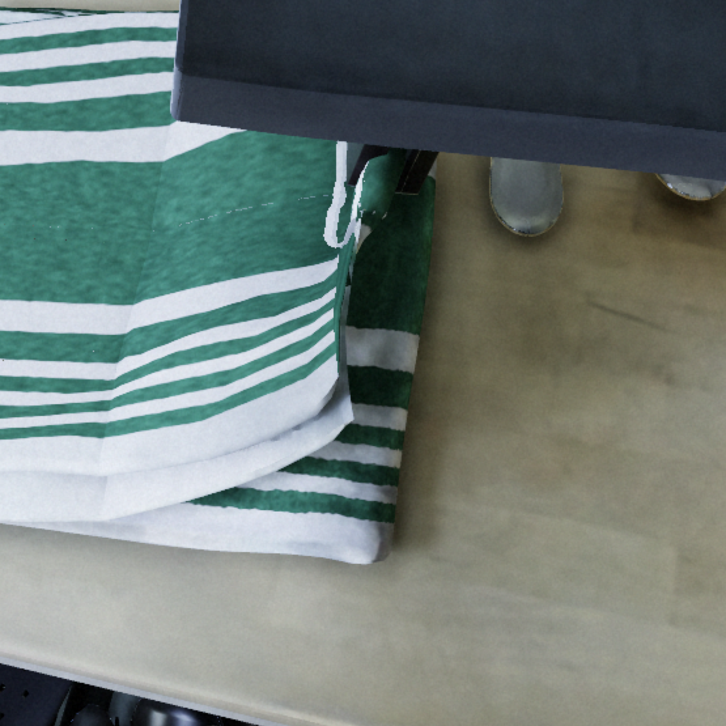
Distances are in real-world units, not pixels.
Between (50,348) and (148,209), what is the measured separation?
2.05 inches

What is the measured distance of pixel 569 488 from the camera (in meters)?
0.319

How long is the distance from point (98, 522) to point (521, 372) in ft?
0.418

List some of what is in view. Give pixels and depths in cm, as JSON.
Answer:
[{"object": "green striped towel", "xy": [221, 369], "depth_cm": 29.3}]

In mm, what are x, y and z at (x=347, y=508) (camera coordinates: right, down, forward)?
(-4, 40, 311)

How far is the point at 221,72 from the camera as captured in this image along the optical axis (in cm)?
10.6

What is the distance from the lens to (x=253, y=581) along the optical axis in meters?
0.310

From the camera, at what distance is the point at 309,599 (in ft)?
1.009

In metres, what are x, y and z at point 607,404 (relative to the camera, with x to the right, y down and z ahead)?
(0.069, 0.012, 0.329)

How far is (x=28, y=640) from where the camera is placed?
0.305 metres

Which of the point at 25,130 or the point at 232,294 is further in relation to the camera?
the point at 25,130

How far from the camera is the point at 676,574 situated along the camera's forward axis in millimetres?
308

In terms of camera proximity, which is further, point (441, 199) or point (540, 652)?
point (441, 199)

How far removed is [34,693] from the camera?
1.400ft

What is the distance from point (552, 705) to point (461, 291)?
122 mm

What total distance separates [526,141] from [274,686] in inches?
8.21

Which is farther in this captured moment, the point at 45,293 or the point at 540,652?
the point at 45,293

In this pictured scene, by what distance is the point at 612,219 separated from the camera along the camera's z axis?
354 mm
